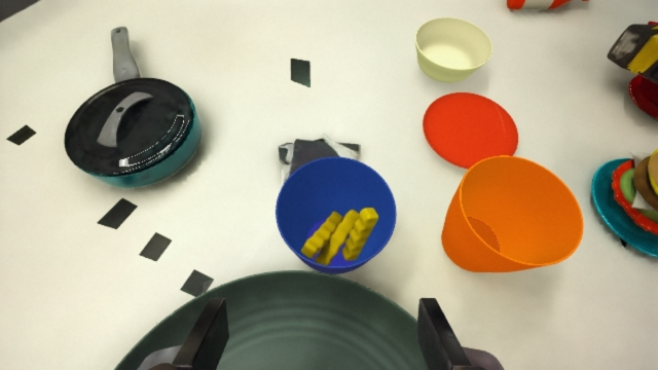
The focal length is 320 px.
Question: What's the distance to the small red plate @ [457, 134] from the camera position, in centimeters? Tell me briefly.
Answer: The small red plate @ [457, 134] lies at roughly 32.6 cm from the camera.

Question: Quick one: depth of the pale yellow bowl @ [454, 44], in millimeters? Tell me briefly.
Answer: The estimated depth of the pale yellow bowl @ [454, 44] from the camera is 378 mm.

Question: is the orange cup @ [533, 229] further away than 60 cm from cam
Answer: no

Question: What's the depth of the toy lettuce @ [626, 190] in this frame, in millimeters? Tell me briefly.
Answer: From where the picture was taken, the toy lettuce @ [626, 190] is about 278 mm away.

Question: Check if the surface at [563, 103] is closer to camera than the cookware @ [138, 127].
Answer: no

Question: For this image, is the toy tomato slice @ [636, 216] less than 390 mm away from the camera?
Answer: yes

